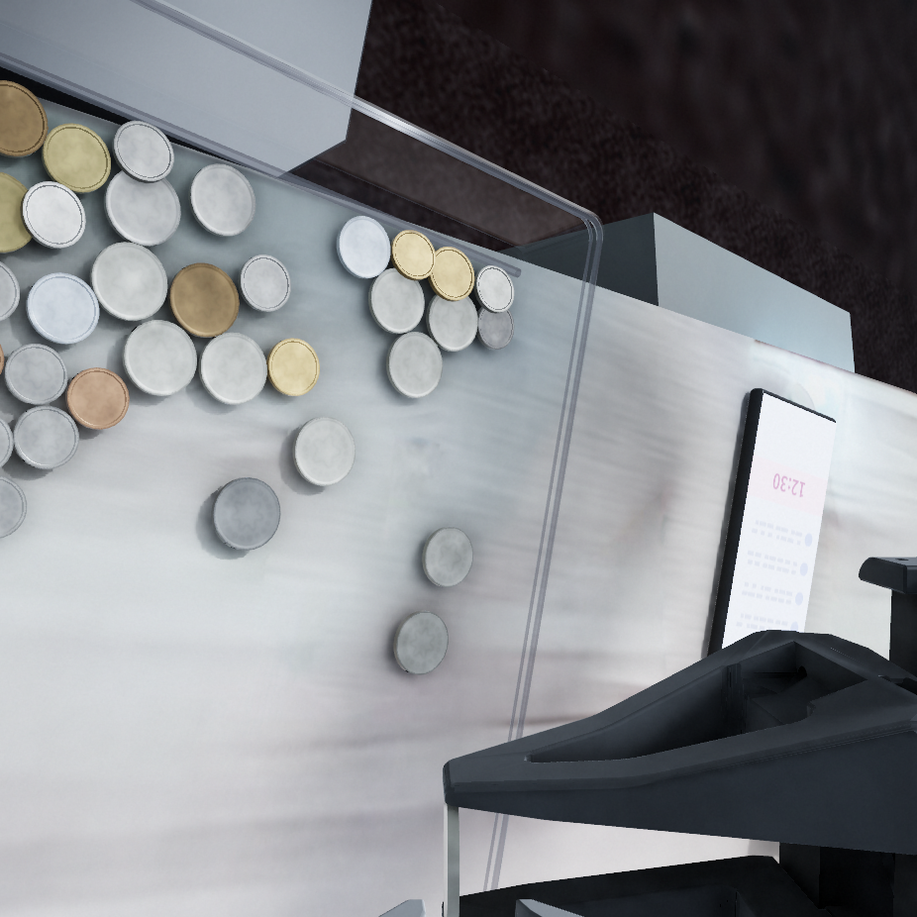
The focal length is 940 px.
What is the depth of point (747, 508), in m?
0.475
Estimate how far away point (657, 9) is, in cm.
148.3
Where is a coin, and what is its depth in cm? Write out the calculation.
Pixel: (229, 361)
Endpoints: (233, 332), (233, 405)
Size in the image = 405 - 332 = 73 px
Real size: about 2.4 cm
Distance from the camera = focal length * real size / size in the image = 940 * 2.4 / 73 = 30.9 cm
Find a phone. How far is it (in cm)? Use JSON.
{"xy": [774, 521], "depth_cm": 48.9}
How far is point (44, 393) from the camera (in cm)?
28.2
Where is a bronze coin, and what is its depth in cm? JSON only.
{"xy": [2, 104], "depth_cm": 27.1}
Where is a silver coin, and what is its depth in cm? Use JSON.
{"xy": [450, 911], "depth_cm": 15.6}
